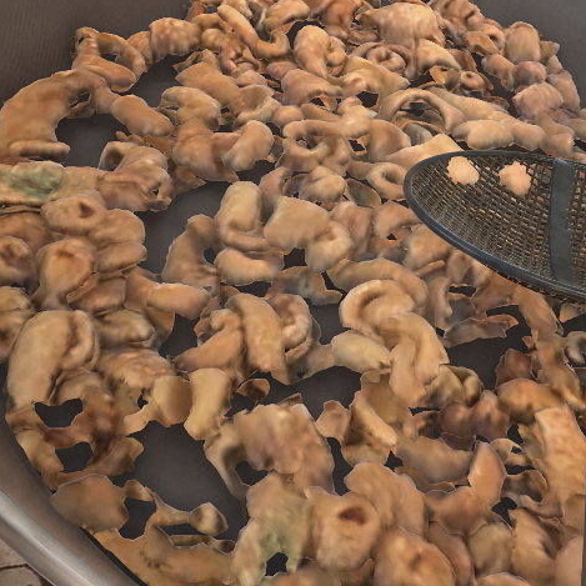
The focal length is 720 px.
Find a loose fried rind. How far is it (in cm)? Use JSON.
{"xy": [382, 481], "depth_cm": 29.8}
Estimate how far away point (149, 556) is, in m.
0.279
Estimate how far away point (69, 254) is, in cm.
33.6
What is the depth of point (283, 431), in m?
0.308
